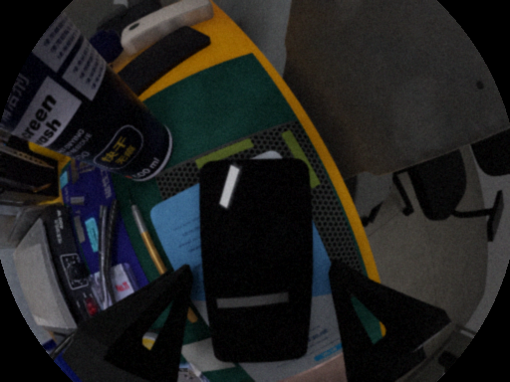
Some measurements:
[request] I need to point straight at the green work mat located at [232, 86]. How much left/right, how much up/down (mm)?
[reply] Roughly 28 mm left and 122 mm up.
[request] relative position of the spot at pixel [269, 223] wrt fingertips in gripper coords
Measure in mm.
[reply] Move the gripper 5 mm right, 21 mm up and 23 mm forward.
[request] Tell me which is closer to the gripper: the spot at pixel [299, 223] or the spot at pixel [247, 69].
[reply] The spot at pixel [299, 223].
